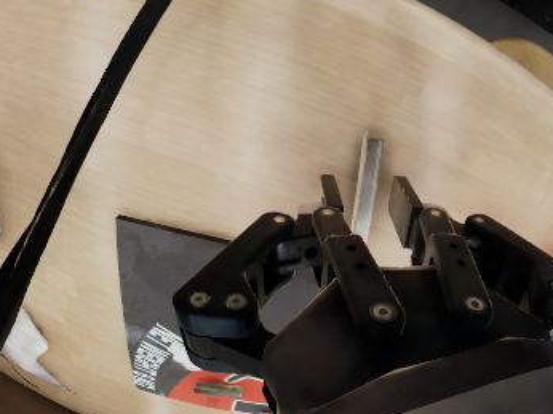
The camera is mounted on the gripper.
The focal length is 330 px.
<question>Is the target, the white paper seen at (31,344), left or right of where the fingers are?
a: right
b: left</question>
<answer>b</answer>
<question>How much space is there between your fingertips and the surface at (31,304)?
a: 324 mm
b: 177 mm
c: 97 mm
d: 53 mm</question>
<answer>a</answer>
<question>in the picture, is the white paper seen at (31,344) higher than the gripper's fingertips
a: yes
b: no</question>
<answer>b</answer>
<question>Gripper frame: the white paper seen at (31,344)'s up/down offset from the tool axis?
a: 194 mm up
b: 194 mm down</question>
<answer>b</answer>
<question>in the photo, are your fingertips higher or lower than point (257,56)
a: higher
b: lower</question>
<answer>b</answer>
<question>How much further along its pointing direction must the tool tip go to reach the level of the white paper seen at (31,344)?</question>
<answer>6 mm</answer>
